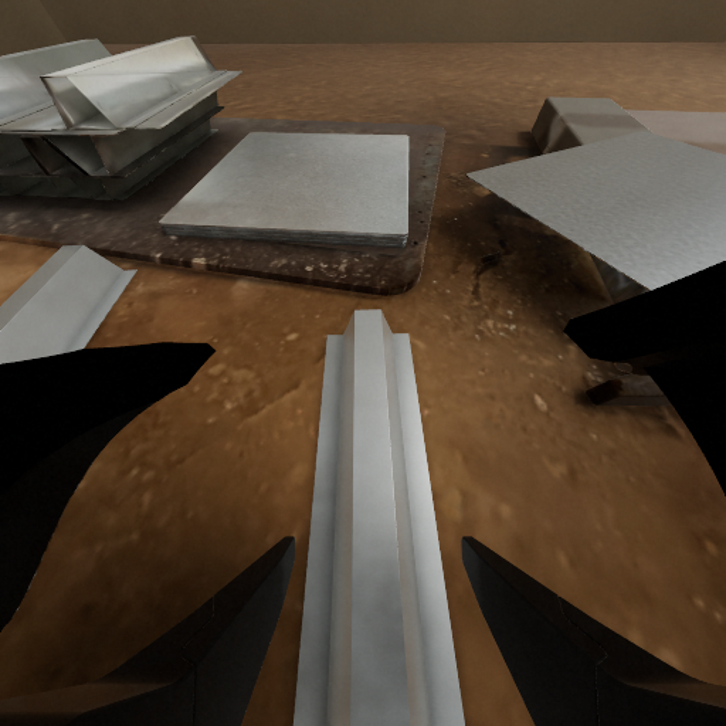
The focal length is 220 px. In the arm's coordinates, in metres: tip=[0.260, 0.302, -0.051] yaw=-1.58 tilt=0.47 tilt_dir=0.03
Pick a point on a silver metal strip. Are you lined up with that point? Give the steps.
Silver metal strip: at (358, 528)
Spot straight below the gripper: (377, 543)
Offset right in the image: about -0.009 m
Offset up in the image: about 0.006 m
Image right, in the arm's axes = (cos(yaw), sin(yaw)) = (cos(-1.58), sin(-1.58)) = (-0.009, -1.000)
Image up, in the arm's axes = (-sin(yaw), cos(yaw)) = (1.000, -0.009)
Move = offset right * image right + offset up * image up = -0.009 * (-0.009, -1.000) + 0.006 * (1.000, -0.009) = (0.006, 0.009) m
New position = tip + move = (0.260, 0.302) + (0.006, 0.009) = (0.266, 0.311) m
Length of the move = sqrt(0.006^2 + 0.009^2) = 0.011 m
Lined up (within 0.02 m)? 0.011 < 0.02, so yes
